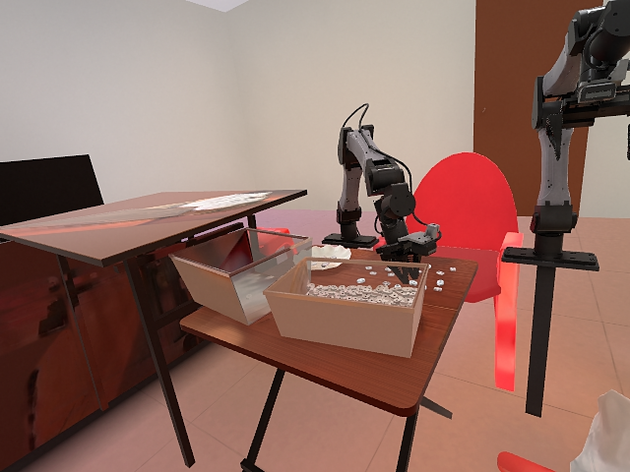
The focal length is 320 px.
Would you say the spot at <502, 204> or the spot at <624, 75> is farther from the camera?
The spot at <502, 204>
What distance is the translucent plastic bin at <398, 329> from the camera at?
542 millimetres
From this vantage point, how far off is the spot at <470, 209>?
1397 millimetres
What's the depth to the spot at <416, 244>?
684 millimetres
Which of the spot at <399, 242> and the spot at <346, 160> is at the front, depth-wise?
The spot at <399, 242>
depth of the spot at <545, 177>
810 millimetres
